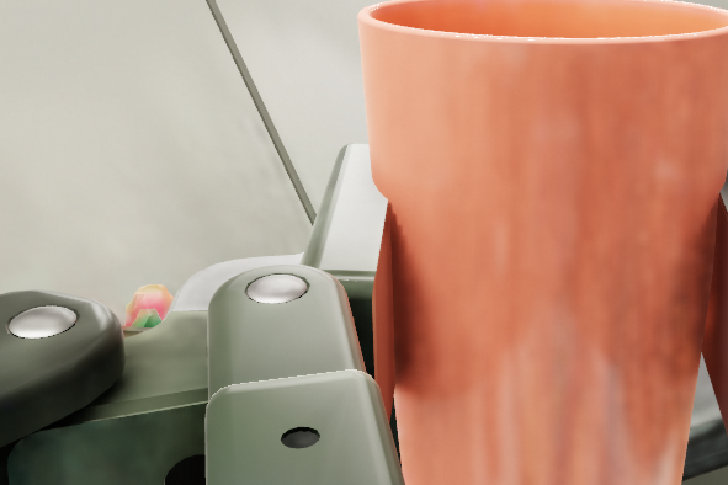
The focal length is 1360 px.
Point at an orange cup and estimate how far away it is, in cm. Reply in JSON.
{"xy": [561, 411], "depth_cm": 13.3}
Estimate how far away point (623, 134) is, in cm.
12.7
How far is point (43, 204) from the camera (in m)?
1.986
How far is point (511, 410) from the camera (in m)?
0.133
